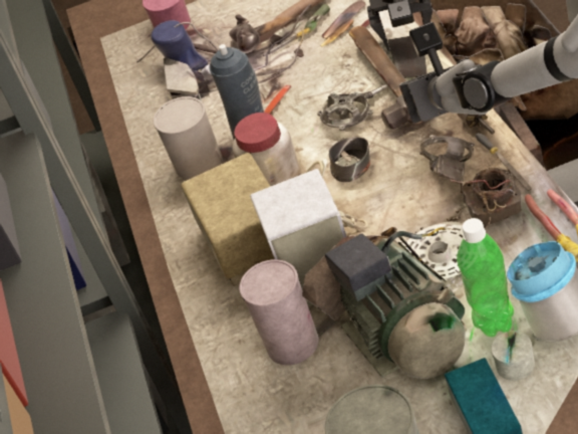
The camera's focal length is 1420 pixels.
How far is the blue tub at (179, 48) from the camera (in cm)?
279.6
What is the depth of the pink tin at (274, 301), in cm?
225.6
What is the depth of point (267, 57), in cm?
274.0
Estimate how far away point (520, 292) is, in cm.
208.8
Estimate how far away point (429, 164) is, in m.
2.438
